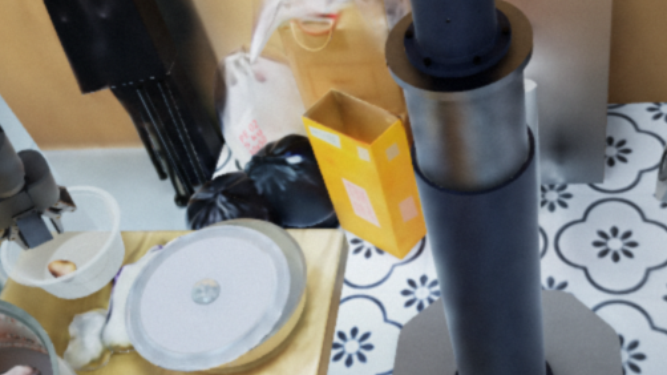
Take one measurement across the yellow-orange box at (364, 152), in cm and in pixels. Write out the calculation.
Real size: about 44.7 cm
Edges: (342, 91), (402, 259)
Size in the image = sqrt((402 - 342)^2 + (259 - 91)^2) = 178 px
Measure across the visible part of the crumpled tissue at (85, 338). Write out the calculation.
Real size: about 7.8 cm
Edges: (83, 313), (89, 369)
Size in the image = sqrt((89 - 83)^2 + (369 - 313)^2) = 56 px
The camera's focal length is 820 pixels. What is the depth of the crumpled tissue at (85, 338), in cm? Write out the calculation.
Depth = focal length * real size / size in the image = 820 * 7.8 / 56 = 114.2 cm
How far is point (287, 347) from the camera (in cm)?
105.1
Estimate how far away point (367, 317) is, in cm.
195.2
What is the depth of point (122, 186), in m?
2.571
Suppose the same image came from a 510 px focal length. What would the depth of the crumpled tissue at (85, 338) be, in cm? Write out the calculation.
Depth = focal length * real size / size in the image = 510 * 7.8 / 56 = 71.0 cm
